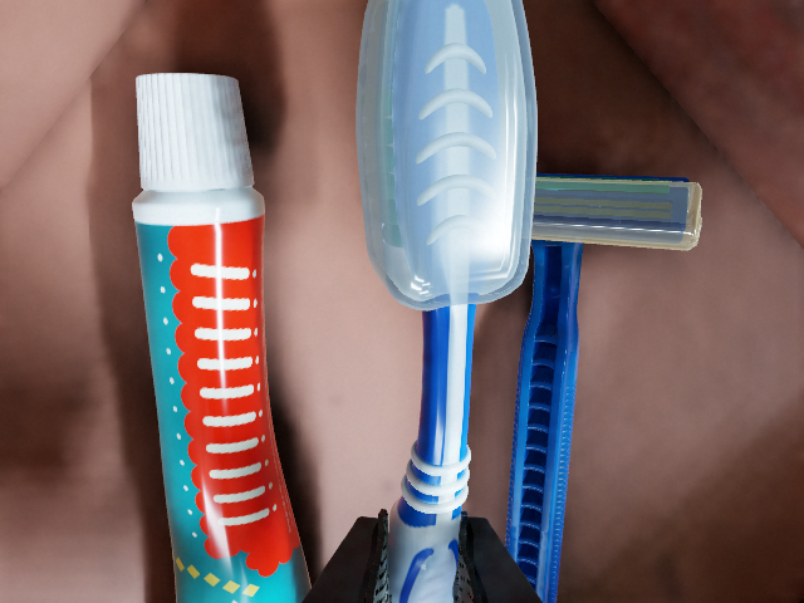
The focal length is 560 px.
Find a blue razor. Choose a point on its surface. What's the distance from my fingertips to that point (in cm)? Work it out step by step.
Where the fingertips would meet: at (422, 527), depth ≈ 9.3 cm
Blue razor: at (553, 410), depth ≈ 10.4 cm
Forward = object depth - fingertip depth = 10.4 - 9.3 = 1.1 cm
Right of the fingertips ≈ 2.5 cm
Down from the fingertips ≈ -1.7 cm
Distance = √(forward² + right² + down²) = √(1.1² + 2.5² + (-1.7)²) = 3.2 cm
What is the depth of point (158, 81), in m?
0.082
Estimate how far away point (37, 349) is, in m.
0.111
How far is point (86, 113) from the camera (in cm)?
9.9
